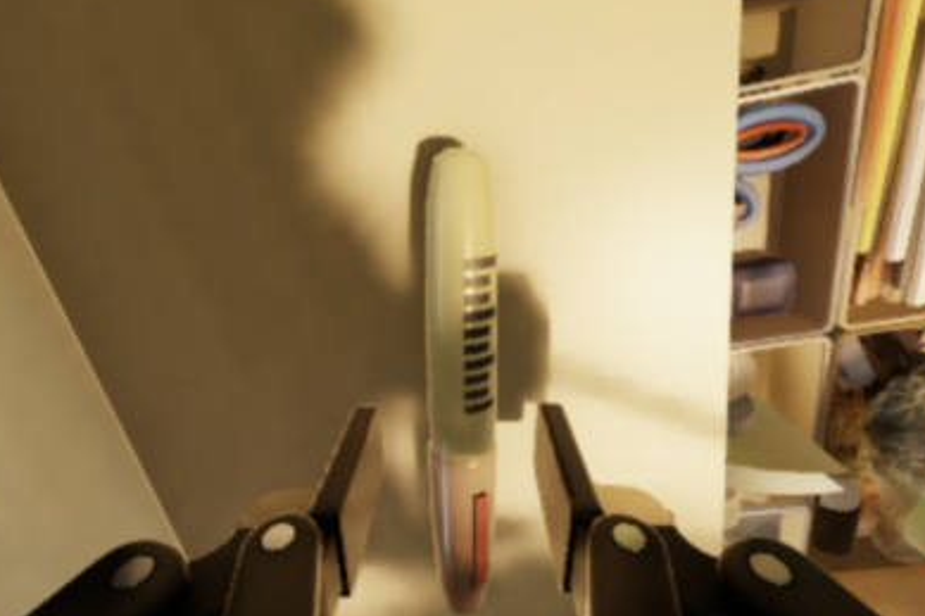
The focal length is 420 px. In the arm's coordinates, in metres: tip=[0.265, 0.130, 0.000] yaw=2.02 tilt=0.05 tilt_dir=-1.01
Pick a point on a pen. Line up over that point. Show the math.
Pen: pixel (907, 267)
Spot straight below the gripper: (460, 403)
Error right in the image ≈ 0.275 m
Error up in the image ≈ 0.005 m
Image right, in the arm's axes = (cos(yaw), sin(yaw)) = (cos(2.02), sin(2.02)) = (-0.434, 0.901)
Image up, in the arm's axes = (-sin(yaw), cos(yaw)) = (-0.901, -0.434)
Move = error right × image right + error up × image up = 0.275 × (-0.434, 0.901) + 0.005 × (-0.901, -0.434) = (-0.124, 0.246) m
New position = tip + move = (0.265, 0.130) + (-0.124, 0.246) = (0.141, 0.376) m
Length of the move = √((-0.124)² + 0.246²) = 0.275 m
Lined up to begin with (within 0.02 m)? 0.275 ≥ 0.02, so no
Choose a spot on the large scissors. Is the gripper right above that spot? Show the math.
Large scissors: pixel (764, 122)
Spot straight below the gripper: (460, 403)
Error right in the image ≈ 0.171 m
Error up in the image ≈ 0.090 m
Image right, in the arm's axes = (cos(yaw), sin(yaw)) = (cos(2.02), sin(2.02)) = (-0.434, 0.901)
Image up, in the arm's axes = (-sin(yaw), cos(yaw)) = (-0.901, -0.434)
Move = error right × image right + error up × image up = 0.171 × (-0.434, 0.901) + 0.090 × (-0.901, -0.434) = (-0.155, 0.115) m
New position = tip + move = (0.265, 0.130) + (-0.155, 0.115) = (0.110, 0.245) m
Length of the move = √((-0.155)² + 0.115²) = 0.193 m
Lined up (within 0.02 m)? 0.193 ≥ 0.02, so no
